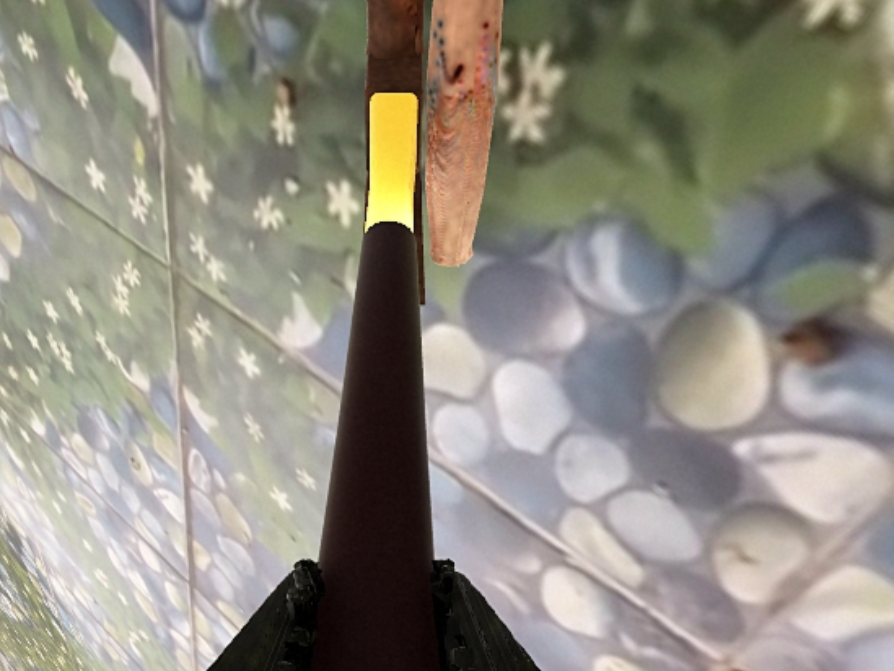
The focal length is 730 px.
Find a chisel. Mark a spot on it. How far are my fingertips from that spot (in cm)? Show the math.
Where the fingertips would meet: pixel (377, 601), depth ≈ 9.9 cm
Chisel: pixel (453, 197), depth ≈ 28.2 cm
Forward = object depth − fingertip depth = 28.2 − 9.9 = 18.3 cm
Right of the fingertips ≈ 3.0 cm
Down from the fingertips ≈ -11.0 cm
Total distance = √(forward² + right² + down²) = √(18.3² + 3.0² + (-11.0)²) = 21.6 cm
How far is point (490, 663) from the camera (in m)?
0.069
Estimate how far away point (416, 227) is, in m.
0.297
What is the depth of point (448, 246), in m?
0.297
